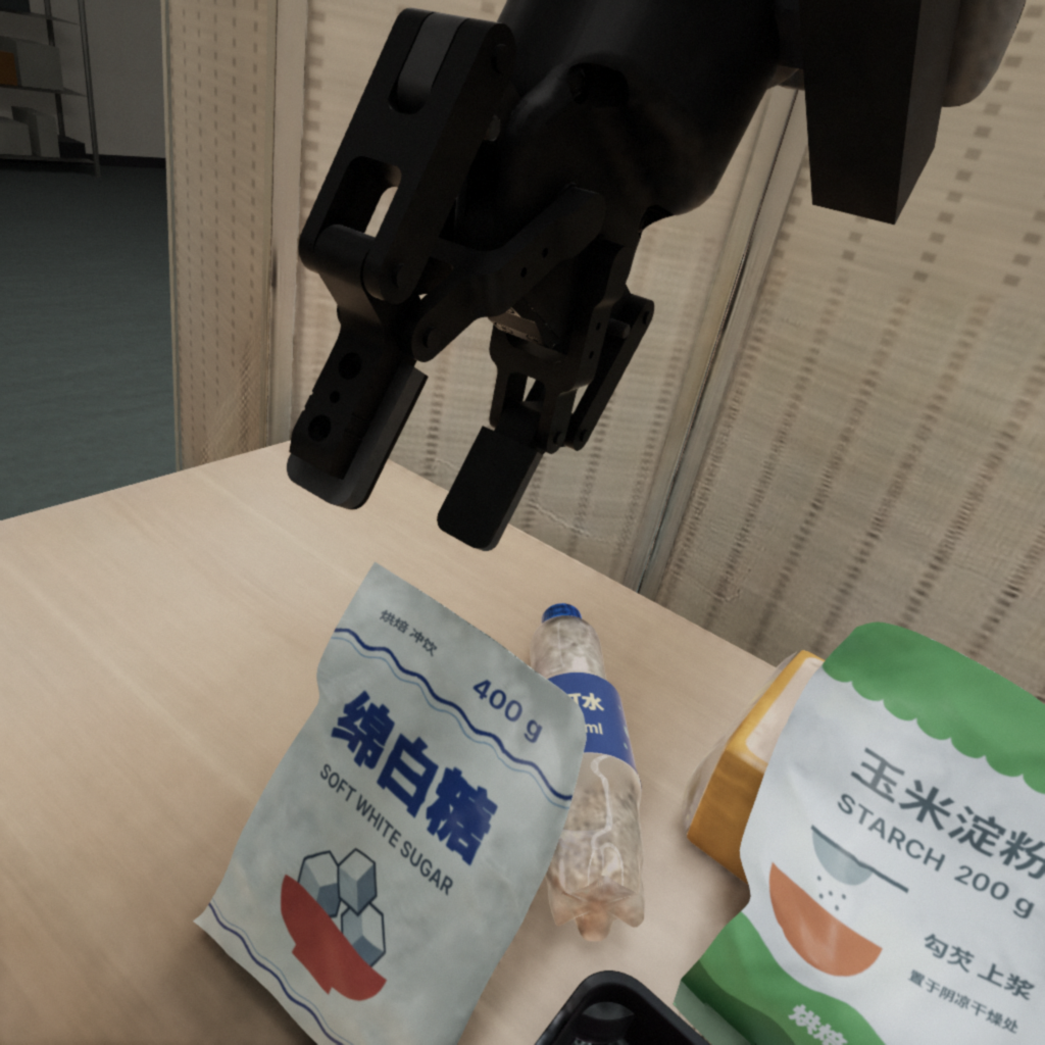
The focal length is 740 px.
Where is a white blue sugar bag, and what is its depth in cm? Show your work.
Position in the image: (460, 739)
Endpoints: (305, 1030), (494, 639)
Size in the image = sqrt((494 - 305)^2 + (1030 - 639)^2) = 434 px
Real size ≈ 17.0 cm
Distance = focal length * real size / size in the image = 740 * 17.0 / 434 = 29.0 cm
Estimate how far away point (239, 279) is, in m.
0.845
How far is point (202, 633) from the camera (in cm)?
50.5
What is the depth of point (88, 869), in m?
0.354
